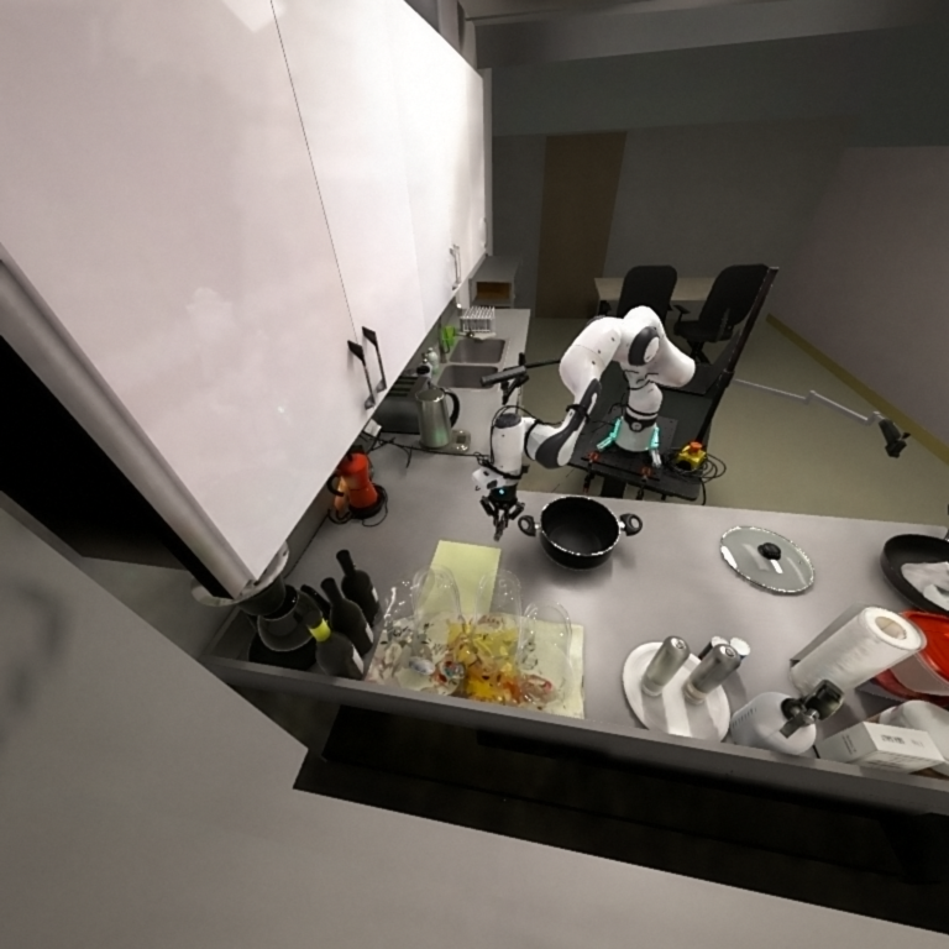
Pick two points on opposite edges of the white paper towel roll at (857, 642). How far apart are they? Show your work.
Physical span ≈ 28.5 cm
Endpoints: (790, 681), (904, 616)
Span in pixels = √((904 − 790)² + (681 − 616)²) = 131 px
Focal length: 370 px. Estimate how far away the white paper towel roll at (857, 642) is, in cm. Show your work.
Distance = focal length × physical span / span in pixels = 370 × 28.5 / 131 = 80.5 cm
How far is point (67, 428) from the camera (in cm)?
35.6
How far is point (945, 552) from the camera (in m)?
1.11
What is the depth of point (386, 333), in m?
1.00
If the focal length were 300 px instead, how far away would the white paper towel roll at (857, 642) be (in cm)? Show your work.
Distance = focal length × physical span / span in pixels = 300 × 28.5 / 131 = 65.3 cm
